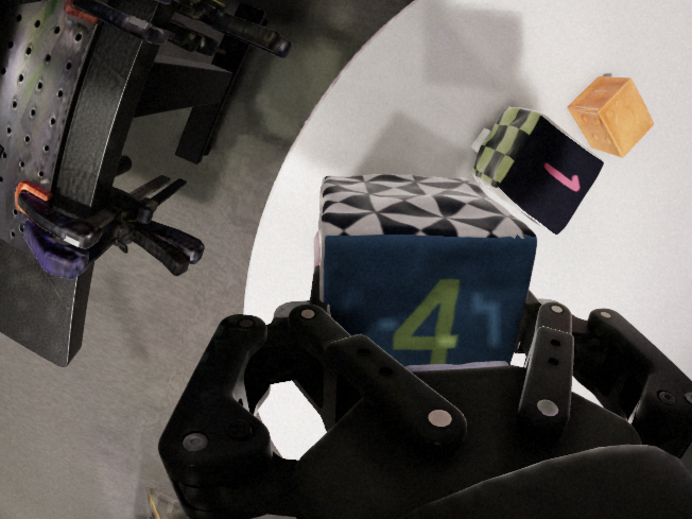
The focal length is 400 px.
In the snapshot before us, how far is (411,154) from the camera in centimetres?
35.1

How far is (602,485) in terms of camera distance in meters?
0.037

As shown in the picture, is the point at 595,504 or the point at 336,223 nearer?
the point at 595,504

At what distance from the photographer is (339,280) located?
0.127 m

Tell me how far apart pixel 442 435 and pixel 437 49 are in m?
0.330

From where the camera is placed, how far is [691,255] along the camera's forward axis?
408 millimetres

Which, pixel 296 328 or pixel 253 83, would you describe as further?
pixel 253 83

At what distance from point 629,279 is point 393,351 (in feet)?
1.430

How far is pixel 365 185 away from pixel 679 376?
0.139 m

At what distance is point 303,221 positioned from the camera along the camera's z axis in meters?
0.372

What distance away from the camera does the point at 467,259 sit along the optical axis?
0.410 ft

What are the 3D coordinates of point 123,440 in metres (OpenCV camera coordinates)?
(-1.021, 0.851, 1.543)

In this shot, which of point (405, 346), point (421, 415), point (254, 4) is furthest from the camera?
point (254, 4)

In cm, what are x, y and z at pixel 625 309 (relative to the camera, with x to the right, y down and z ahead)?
(36.3, 6.7, 43.4)

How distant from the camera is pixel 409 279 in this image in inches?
5.02

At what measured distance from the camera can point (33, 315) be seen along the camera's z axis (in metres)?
0.356

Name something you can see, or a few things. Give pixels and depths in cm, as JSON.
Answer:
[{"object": "small orange cube", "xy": [601, 119], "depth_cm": 28.8}]

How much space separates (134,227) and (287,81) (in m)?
0.745
